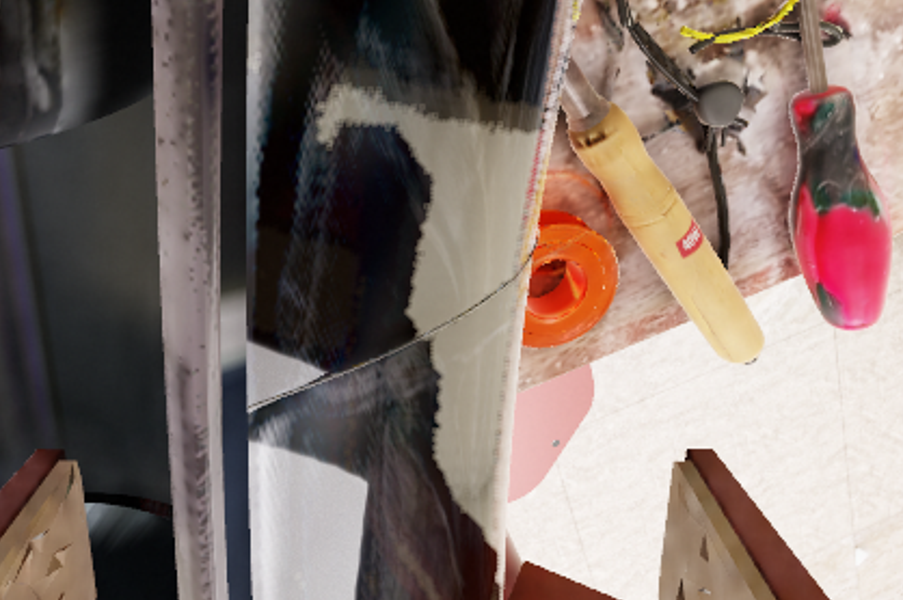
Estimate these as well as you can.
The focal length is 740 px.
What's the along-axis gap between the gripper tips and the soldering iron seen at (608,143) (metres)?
0.171
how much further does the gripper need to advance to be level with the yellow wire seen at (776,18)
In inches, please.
7.6
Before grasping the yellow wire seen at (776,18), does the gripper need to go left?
no
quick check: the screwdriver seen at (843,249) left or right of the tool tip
right
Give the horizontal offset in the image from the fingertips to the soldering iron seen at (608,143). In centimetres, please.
right: 7.4
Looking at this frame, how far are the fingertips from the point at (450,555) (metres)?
0.037
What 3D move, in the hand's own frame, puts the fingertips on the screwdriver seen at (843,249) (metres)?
right: 0.171, down: 0.026, forward: 0.187
